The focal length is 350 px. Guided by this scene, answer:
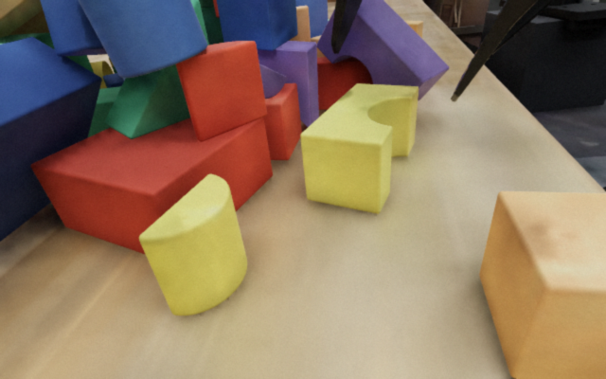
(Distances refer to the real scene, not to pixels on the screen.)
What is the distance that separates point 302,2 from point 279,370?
11.45 inches

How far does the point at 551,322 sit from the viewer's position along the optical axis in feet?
0.259

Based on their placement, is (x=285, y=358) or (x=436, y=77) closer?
(x=285, y=358)

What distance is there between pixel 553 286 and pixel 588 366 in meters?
0.030

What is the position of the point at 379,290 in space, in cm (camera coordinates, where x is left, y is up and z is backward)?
(-2.7, -3.5, -12.3)

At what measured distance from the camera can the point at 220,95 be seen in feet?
0.506

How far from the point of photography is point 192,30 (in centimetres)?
13.4

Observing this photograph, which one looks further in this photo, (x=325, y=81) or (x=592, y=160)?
(x=592, y=160)

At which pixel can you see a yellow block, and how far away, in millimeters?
[384, 118], 187 millimeters

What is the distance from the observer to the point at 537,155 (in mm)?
189

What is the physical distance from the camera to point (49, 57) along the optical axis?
16.1 centimetres

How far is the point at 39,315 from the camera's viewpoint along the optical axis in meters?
0.128

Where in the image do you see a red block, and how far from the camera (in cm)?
[221, 107], 15.7 cm

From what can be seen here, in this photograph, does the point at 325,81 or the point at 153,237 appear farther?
the point at 325,81

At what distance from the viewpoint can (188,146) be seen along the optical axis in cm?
15.4

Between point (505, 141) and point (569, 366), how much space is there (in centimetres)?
14.8

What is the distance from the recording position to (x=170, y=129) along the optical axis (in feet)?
0.569

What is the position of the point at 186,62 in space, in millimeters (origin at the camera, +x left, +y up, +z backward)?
(46, 50, -139)

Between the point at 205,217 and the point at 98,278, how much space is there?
0.068m
